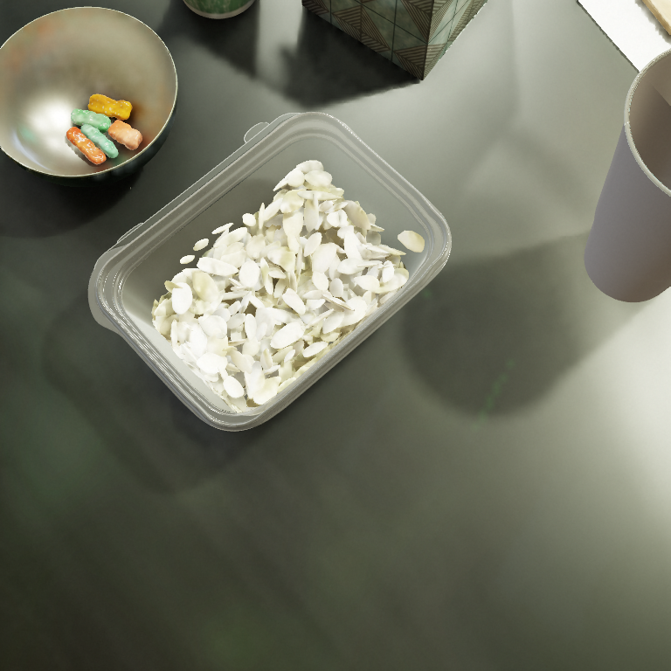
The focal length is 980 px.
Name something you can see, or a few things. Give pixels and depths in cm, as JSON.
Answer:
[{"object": "off-white flakes", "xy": [210, 356], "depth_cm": 58.3}]

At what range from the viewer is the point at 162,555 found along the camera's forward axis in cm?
58.1

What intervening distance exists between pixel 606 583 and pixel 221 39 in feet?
1.46

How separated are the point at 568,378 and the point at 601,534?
97 mm

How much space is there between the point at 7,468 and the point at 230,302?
6.68 inches

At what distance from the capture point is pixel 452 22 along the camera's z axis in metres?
0.65

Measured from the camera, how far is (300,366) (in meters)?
0.60

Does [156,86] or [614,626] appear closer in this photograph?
[614,626]

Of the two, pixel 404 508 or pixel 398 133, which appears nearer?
pixel 404 508

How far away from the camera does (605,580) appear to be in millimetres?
574

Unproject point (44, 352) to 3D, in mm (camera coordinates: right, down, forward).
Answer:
(-185, 11, 622)

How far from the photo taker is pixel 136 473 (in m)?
0.60

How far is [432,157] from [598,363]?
0.581 ft

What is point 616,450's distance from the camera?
599 mm

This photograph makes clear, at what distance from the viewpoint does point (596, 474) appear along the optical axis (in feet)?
1.95

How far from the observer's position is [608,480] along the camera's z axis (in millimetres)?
593

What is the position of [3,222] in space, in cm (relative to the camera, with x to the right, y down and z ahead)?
(-22.1, -7.5, 65.1)

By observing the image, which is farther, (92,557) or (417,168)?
(417,168)
